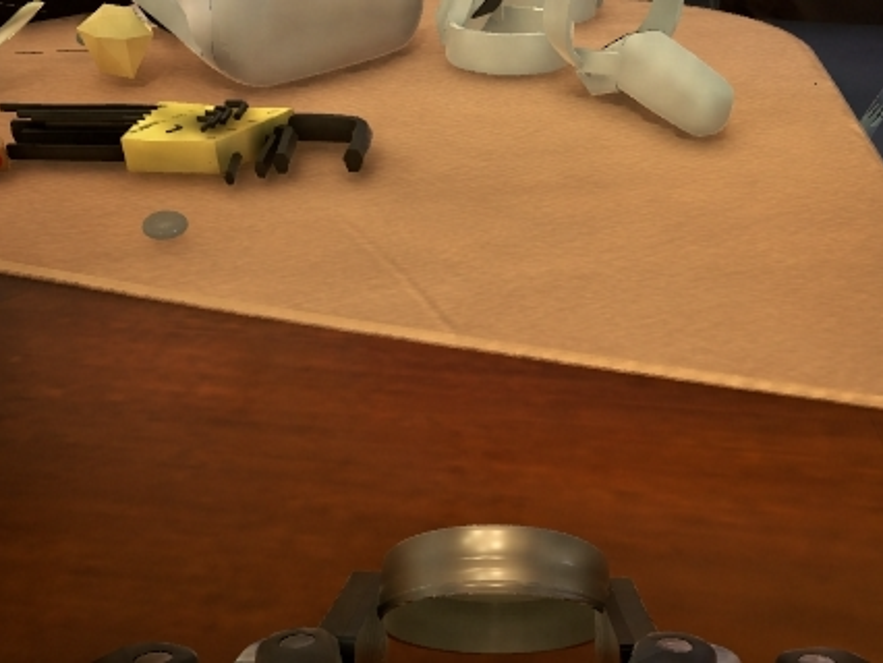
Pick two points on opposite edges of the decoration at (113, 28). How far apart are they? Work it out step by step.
Real size ≈ 4.1 cm
Edges: (96, 64), (125, 6)
Size in pixels = √((125 − 96)² + (64 − 6)²) = 65 px
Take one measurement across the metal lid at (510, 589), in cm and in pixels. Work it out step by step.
Real size ≈ 3.9 cm
Edges: (381, 589), (606, 589)
Size in pixels = 606 − 381 = 225 px
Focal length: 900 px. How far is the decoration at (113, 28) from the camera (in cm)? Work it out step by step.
Distance = focal length × real size ÷ size in pixels = 900 × 4.1 ÷ 65 = 56.8 cm
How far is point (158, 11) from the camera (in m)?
0.569
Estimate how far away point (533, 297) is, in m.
0.361
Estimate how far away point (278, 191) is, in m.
0.445
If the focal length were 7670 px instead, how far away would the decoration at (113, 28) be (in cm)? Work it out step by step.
Distance = focal length × real size ÷ size in pixels = 7670 × 4.1 ÷ 65 = 483.8 cm
